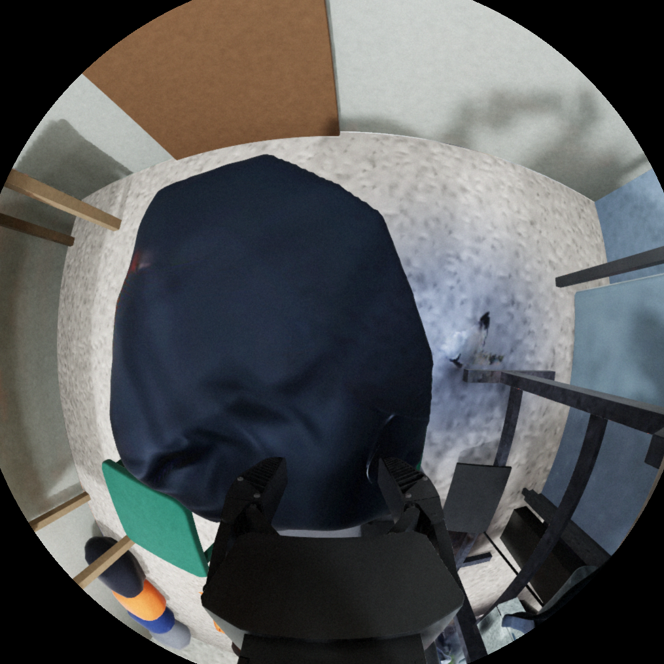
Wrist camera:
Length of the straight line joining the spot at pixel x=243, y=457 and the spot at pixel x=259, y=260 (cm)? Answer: 20.7 cm.
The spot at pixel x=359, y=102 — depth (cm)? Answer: 63.9 cm.
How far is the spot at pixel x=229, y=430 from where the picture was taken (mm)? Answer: 227 mm.
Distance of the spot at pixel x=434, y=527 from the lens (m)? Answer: 0.087 m.
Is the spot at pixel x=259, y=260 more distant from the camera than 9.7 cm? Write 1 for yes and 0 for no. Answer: 1
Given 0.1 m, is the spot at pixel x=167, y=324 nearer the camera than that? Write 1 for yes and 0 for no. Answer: 0
